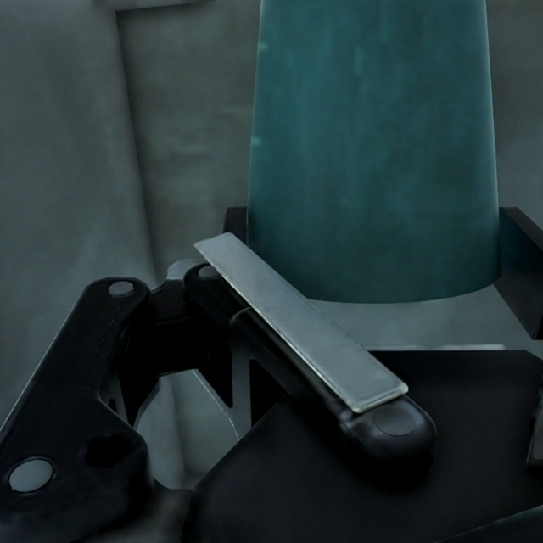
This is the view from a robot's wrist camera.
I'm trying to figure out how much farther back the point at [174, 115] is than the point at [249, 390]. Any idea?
Along the viewing axis, the point at [174, 115] lies beyond the point at [249, 390] by 12.2cm.
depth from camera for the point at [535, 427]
Measured from the camera, the point at [535, 427] is 7.1cm away.
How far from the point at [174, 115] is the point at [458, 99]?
The segment joining the point at [458, 99] and the point at [174, 115] has a length of 12.9cm.
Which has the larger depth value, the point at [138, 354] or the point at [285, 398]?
Between the point at [285, 398] and the point at [138, 354], the one that lies farther from the camera is the point at [138, 354].
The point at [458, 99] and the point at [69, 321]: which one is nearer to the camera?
In the depth comparison of the point at [458, 99] and the point at [69, 321], the closer one is the point at [69, 321].
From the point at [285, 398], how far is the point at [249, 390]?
The point at [249, 390] lies at a distance from the point at [285, 398] of about 1.3cm.
